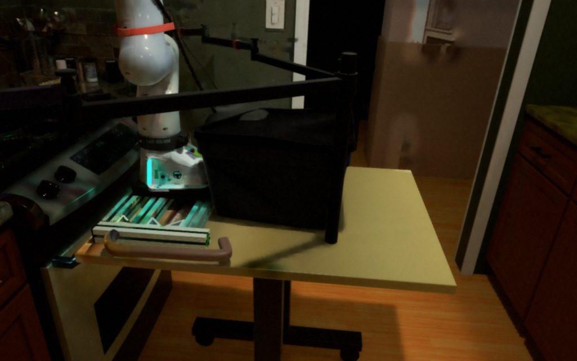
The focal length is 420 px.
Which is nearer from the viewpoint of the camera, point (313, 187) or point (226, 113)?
point (313, 187)

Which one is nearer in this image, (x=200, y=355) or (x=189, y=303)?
(x=200, y=355)

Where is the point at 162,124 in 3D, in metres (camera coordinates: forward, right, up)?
(1.082, -0.326, 0.144)

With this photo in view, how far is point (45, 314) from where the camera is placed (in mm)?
1036

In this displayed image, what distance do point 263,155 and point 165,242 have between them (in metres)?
0.307

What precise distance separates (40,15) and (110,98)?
2.013 ft

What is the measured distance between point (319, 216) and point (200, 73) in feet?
3.516

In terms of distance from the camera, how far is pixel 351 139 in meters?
0.995

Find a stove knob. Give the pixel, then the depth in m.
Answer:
(43, 190), 0.943 m

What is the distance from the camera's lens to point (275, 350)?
1232 millimetres

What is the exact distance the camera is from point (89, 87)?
1.733 metres

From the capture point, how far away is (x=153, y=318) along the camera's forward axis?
171.0 cm

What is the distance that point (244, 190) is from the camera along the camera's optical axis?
3.481 ft

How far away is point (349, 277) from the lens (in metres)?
0.908

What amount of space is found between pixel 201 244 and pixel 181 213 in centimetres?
18.9

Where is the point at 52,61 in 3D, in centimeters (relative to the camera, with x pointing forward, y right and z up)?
(185.2, -104.8, 52.8)

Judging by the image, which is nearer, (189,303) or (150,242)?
(150,242)

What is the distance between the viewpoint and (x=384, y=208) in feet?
3.880
